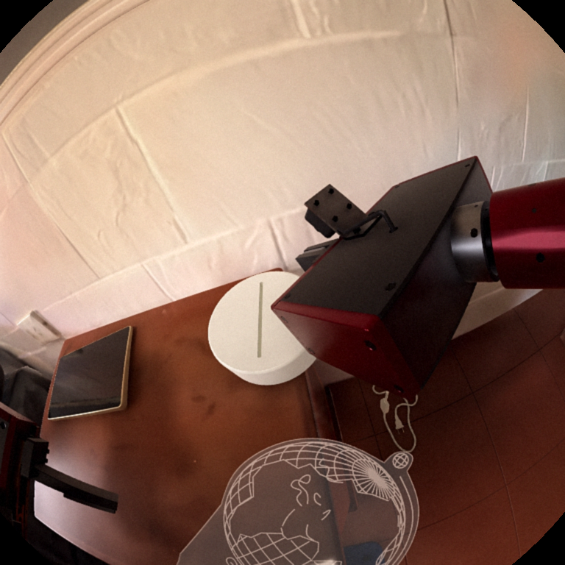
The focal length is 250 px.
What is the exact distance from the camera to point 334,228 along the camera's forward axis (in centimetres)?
15.2

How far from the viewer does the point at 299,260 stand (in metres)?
0.233

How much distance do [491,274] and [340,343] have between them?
72mm

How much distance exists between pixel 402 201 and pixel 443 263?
71 mm

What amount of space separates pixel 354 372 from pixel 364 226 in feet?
0.276

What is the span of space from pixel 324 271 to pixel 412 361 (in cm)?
6.9

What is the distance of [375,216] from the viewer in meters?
0.117

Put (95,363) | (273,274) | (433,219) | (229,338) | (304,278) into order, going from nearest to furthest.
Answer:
(433,219) → (304,278) → (229,338) → (273,274) → (95,363)

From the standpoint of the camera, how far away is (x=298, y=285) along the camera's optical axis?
0.142 meters

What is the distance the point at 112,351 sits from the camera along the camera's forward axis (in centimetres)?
27.4

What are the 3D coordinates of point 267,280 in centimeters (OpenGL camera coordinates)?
(-1.4, 0.2, -23.6)

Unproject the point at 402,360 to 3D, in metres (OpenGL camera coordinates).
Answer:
(0.041, -0.027, -0.077)

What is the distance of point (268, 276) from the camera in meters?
0.239

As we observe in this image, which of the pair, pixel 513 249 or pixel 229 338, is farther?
pixel 229 338

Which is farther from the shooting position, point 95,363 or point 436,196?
point 95,363

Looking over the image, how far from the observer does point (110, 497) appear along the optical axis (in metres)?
0.093

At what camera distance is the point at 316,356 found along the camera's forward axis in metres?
0.145
